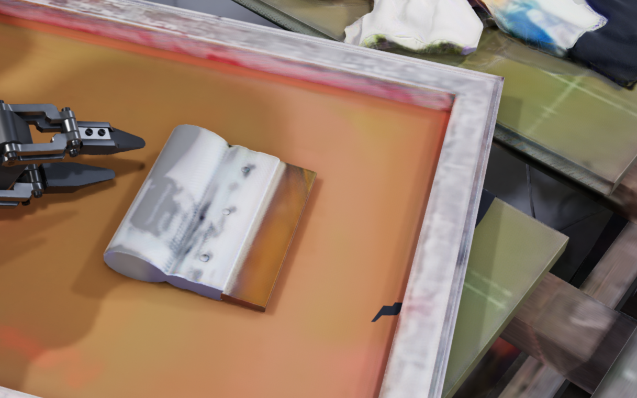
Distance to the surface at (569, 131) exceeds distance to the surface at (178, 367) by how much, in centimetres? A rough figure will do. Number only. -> 21
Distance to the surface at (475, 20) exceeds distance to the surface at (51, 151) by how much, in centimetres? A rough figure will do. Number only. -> 29
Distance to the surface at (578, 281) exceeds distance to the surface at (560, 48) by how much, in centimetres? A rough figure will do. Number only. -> 54
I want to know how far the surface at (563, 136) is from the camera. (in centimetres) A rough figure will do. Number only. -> 86
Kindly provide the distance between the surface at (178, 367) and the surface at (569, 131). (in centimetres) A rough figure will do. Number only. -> 43
